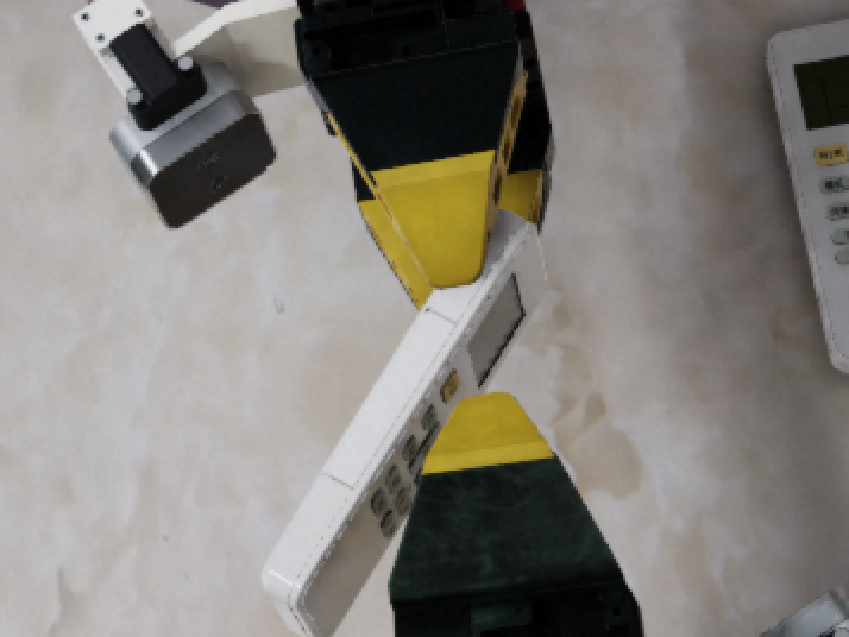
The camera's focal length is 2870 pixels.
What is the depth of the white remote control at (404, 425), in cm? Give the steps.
True size ≈ 12.8 cm
Endpoints: (292, 608), (531, 223)
Size in the image = √((531 - 292)² + (608 - 223)²) = 453 px
Depth = focal length × true size / size in the image = 2870 × 12.8 / 453 = 81.1 cm
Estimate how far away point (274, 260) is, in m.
1.039
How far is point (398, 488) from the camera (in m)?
0.811
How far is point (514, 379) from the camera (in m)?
1.012
